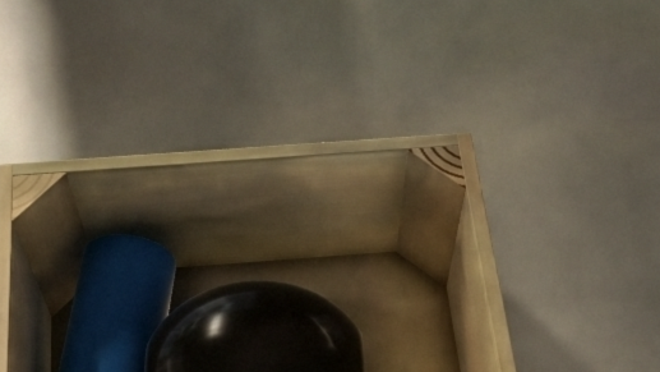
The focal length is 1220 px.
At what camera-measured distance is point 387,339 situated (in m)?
0.375

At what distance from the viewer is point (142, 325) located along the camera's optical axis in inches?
13.74

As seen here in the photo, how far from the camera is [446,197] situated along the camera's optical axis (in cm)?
34.6

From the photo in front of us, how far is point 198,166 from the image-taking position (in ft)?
1.117

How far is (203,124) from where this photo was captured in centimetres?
42.2

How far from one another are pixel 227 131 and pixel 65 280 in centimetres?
8.2

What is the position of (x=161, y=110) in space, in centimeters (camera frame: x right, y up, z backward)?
(-5.8, 2.6, -42.5)

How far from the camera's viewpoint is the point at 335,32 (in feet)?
1.461

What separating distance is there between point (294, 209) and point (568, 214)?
99 millimetres

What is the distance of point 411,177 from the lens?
352 mm

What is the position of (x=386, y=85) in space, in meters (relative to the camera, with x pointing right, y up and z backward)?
(0.020, 0.036, -0.433)

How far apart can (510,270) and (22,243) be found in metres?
0.154

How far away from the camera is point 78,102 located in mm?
426

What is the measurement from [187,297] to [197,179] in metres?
0.051

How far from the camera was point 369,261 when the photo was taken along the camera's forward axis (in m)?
0.389

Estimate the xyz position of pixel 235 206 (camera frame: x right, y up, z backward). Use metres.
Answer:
(-0.028, -0.006, -0.360)
